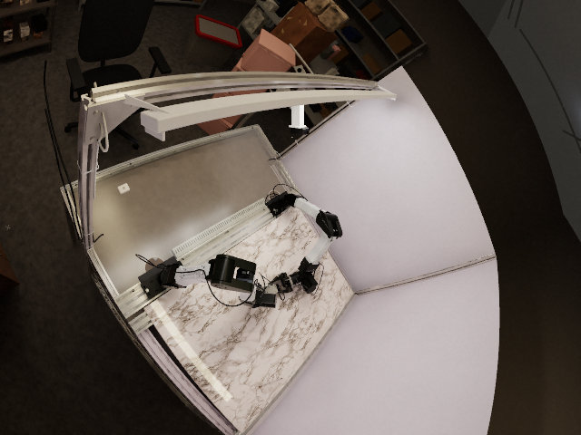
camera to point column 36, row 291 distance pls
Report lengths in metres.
1.05 meters
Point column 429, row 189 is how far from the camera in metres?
1.22 meters
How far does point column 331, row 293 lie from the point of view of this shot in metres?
1.57 meters
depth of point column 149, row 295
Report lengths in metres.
0.90 meters
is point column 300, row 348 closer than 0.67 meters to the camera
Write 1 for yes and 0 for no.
0
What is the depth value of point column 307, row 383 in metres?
1.13 meters
